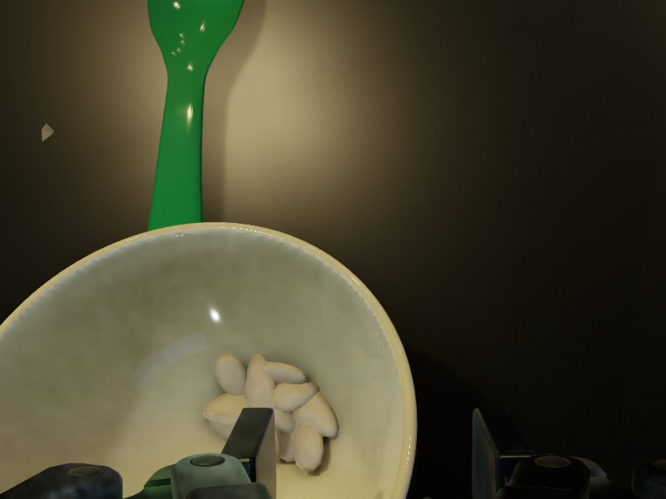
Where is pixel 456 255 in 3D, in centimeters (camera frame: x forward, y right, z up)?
(26.6, 3.6, -0.2)

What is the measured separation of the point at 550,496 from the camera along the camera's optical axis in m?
0.123

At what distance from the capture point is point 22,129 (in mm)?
313

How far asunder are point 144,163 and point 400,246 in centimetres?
9.0

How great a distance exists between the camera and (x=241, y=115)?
293 mm

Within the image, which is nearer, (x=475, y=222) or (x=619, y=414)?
(x=619, y=414)

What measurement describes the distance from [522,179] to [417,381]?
0.216 ft

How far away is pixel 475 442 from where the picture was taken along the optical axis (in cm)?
19.0

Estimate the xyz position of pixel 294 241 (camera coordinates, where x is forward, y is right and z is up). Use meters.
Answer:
(0.224, -0.009, 0.002)

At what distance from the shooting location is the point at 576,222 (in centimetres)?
25.8

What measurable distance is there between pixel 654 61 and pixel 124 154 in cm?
16.7

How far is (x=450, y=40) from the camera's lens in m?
0.280

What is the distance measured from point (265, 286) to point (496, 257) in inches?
2.70

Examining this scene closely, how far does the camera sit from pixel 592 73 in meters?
0.266

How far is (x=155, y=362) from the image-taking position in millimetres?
256

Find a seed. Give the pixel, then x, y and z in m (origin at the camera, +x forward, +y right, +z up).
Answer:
[319,406], at (0.247, -0.004, -0.042)

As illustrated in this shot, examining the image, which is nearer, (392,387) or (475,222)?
(392,387)

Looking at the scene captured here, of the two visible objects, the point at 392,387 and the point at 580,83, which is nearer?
the point at 392,387
